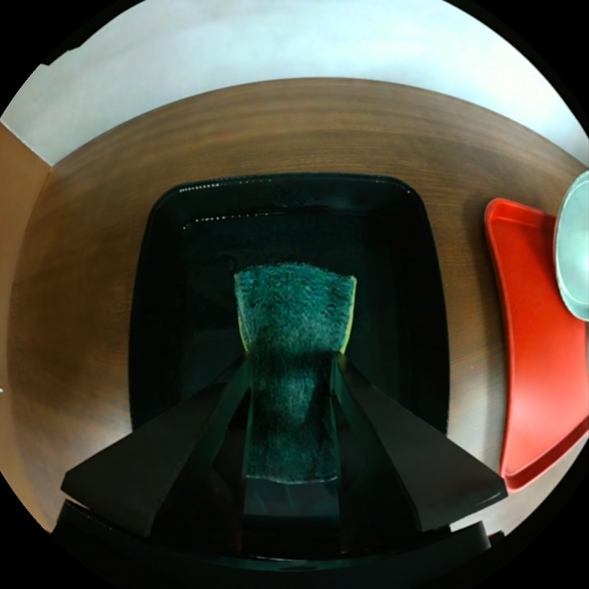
[request] Pick the nearer of the spot at x=390, y=118 and the spot at x=69, y=304.
[reply] spot at x=69, y=304
[request] The spot at x=317, y=241 is how far from the camera? (in centimeters)
[reply] 16.2
[request] How far back from the lens is the spot at x=461, y=184? (in centimeters)
[reply] 18.8
[request] Checking: how far is the spot at x=366, y=143 from my camera right now? (in centimeters)
[reply] 20.0
[request] Which one is deeper in the image, the spot at x=444, y=149 or the spot at x=339, y=313?
[reply] spot at x=444, y=149
[request] Distance of the spot at x=317, y=241 relative to the spot at x=444, y=149? (in centimeters)
[reply] 21.1
